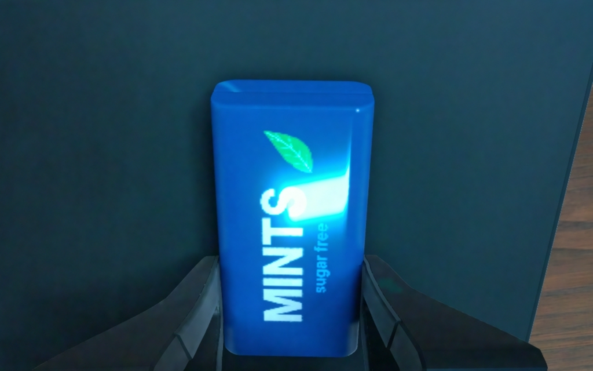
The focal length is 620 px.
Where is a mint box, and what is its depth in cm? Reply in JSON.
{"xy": [294, 184], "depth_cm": 15.3}
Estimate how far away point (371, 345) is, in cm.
16.2
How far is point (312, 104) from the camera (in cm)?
14.5
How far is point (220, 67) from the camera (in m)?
0.165
